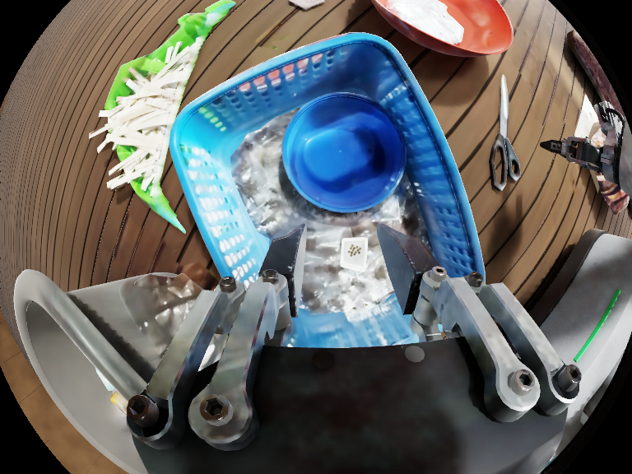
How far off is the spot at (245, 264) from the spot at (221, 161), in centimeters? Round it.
about 17 cm
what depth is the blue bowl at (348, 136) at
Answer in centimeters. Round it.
about 34 cm
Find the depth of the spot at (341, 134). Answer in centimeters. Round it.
about 34 cm
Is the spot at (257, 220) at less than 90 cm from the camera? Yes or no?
yes
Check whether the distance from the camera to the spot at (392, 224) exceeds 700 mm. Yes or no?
no
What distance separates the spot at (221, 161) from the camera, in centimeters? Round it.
about 34 cm
